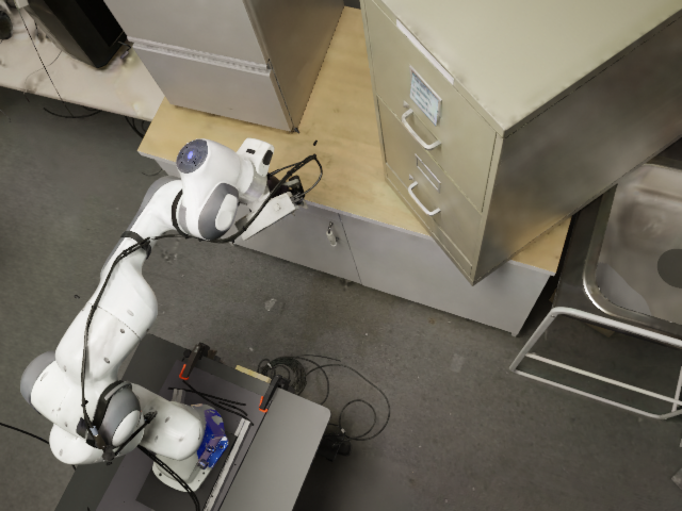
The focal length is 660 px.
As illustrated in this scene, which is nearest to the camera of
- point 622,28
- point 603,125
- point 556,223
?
point 622,28

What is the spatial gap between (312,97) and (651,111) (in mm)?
937

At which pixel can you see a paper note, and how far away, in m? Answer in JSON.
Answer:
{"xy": [424, 100], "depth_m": 1.150}

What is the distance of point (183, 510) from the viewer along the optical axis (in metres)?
1.698

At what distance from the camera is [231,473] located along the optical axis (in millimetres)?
1748

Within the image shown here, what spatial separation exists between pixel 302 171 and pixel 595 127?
86.2cm

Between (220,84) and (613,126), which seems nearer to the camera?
(613,126)

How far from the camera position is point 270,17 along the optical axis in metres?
1.515

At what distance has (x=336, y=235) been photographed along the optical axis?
209.7 cm

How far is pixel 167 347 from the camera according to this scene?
1.902 meters

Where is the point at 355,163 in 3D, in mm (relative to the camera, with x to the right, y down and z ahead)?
(40, -257, 1839)

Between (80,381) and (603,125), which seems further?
(603,125)

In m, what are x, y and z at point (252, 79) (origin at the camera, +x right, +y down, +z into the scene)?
(-0.221, -0.438, 1.640)

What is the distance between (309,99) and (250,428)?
948 mm

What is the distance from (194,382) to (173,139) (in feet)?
2.322

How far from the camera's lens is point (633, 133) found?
1411 millimetres

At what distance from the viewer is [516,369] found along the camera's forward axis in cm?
245.1

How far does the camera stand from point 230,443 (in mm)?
1740
